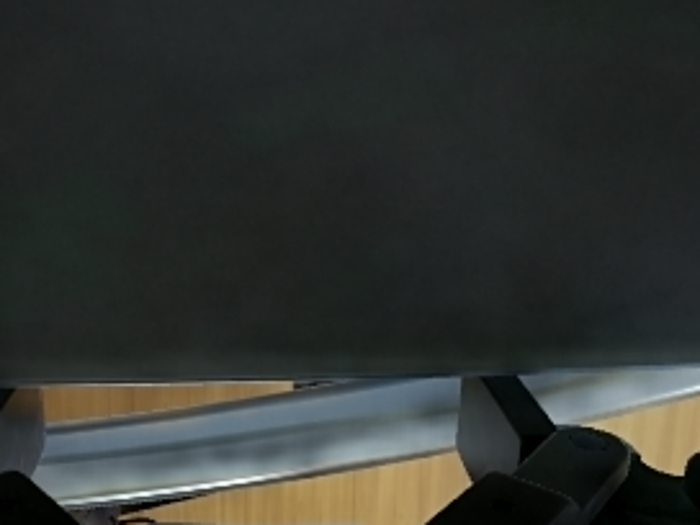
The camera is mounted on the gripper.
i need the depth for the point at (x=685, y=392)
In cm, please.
20.8
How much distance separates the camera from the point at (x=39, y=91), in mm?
129
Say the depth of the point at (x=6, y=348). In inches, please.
5.3
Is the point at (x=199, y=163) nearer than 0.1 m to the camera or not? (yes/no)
no
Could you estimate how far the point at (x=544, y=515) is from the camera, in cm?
10.0
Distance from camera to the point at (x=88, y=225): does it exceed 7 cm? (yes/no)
yes
